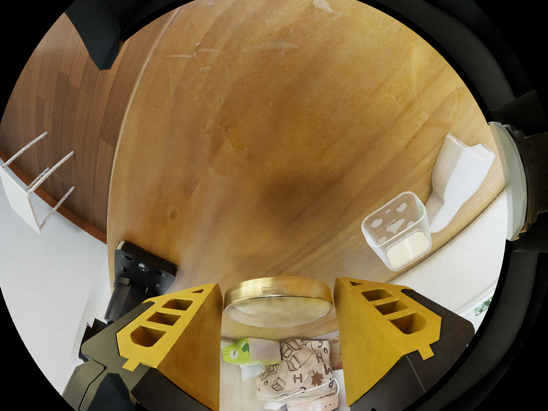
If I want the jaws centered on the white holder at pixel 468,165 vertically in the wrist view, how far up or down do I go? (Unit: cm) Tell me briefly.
6.6 centimeters up in the wrist view.
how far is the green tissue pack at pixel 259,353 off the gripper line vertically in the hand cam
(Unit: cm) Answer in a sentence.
Go 38.8 centimeters down.
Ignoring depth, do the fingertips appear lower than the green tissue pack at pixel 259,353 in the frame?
No.
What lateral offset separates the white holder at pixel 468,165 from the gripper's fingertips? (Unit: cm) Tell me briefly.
13.5 centimeters to the right or so.
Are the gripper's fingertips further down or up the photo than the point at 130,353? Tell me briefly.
The gripper's fingertips are further up in the photo.
